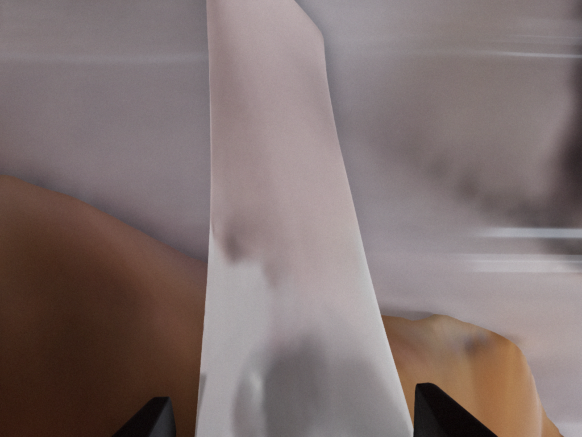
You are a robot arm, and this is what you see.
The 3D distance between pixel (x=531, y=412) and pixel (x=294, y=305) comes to 17 cm.
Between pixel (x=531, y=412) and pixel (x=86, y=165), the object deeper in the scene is pixel (x=531, y=412).
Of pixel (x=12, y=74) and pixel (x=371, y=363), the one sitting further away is pixel (x=12, y=74).
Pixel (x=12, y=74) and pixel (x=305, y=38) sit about 8 cm from each other.
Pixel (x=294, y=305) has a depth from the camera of 11 cm.
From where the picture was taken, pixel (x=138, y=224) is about 19 cm away.
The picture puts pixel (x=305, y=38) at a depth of 16 cm.
